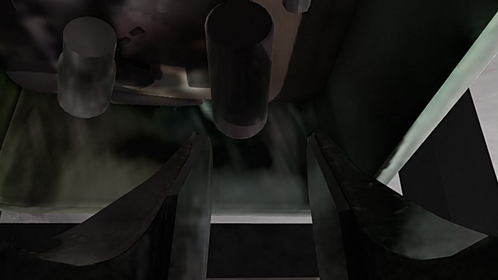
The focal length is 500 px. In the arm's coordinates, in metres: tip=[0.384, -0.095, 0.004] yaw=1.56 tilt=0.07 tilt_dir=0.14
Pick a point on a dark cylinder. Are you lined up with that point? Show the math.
Dark cylinder: pixel (252, 51)
Spot straight below the gripper: (254, 107)
Offset right in the picture ≈ 0.001 m
Offset up in the picture ≈ 0.026 m
Picture right, in the arm's axes = (cos(yaw), sin(yaw)) = (cos(1.56), sin(1.56)) = (0.011, 1.000)
Picture up, in the arm's axes = (-sin(yaw), cos(yaw)) = (-1.000, 0.011)
Move = offset right * picture right + offset up * picture up = 0.001 * (0.011, 1.000) + 0.026 * (-1.000, 0.011) = (-0.026, 0.001) m
Target = tip + move = (0.384, -0.095) + (-0.026, 0.001) = (0.358, -0.094) m
Distance to move = sqrt((-0.026)^2 + 0.001^2) = 0.026 m
Lined up (within 0.02 m)? 0.026 >= 0.02, so no
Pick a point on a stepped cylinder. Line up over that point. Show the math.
Stepped cylinder: pixel (85, 61)
Spot straight below the gripper: (254, 107)
Offset right in the picture ≈ -0.043 m
Offset up in the picture ≈ 0.022 m
Picture right, in the arm's axes = (cos(yaw), sin(yaw)) = (cos(1.56), sin(1.56)) = (0.011, 1.000)
Picture up, in the arm's axes = (-sin(yaw), cos(yaw)) = (-1.000, 0.011)
Move = offset right * picture right + offset up * picture up = -0.043 * (0.011, 1.000) + 0.022 * (-1.000, 0.011) = (-0.022, -0.043) m
Target = tip + move = (0.384, -0.095) + (-0.022, -0.043) = (0.362, -0.138) m
Distance to move = sqrt((-0.022)^2 + (-0.043)^2) = 0.048 m
Lined up to begin with (within 0.02 m)? 0.048 >= 0.02, so no
